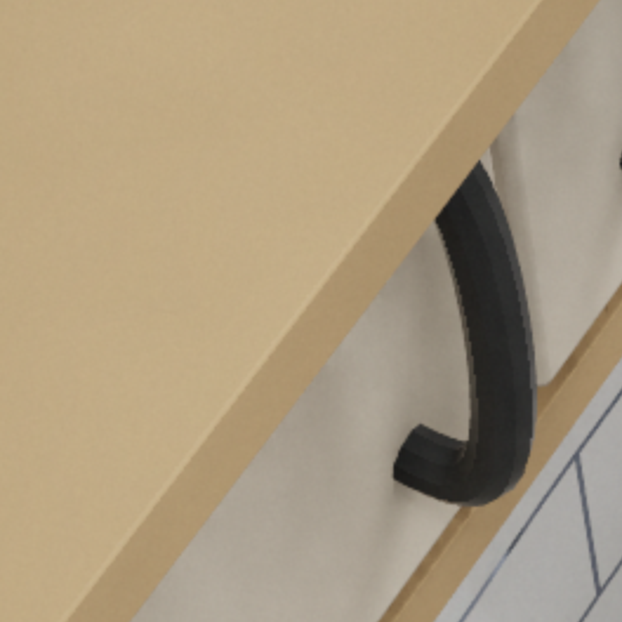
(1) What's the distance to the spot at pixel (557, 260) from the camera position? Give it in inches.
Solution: 22.7in, roughly.
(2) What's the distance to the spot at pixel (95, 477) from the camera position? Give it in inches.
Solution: 15.9in, roughly.
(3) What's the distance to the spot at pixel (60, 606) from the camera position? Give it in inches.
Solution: 15.6in, roughly.
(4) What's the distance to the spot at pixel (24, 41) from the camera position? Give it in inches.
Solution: 17.3in, roughly.
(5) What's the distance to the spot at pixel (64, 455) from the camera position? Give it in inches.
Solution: 16.0in, roughly.
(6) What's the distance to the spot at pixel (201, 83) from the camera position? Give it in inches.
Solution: 17.1in, roughly.
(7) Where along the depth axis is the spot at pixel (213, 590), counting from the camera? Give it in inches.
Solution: Maybe 20.7in.
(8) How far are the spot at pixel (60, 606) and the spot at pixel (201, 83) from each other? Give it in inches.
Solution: roughly 2.3in
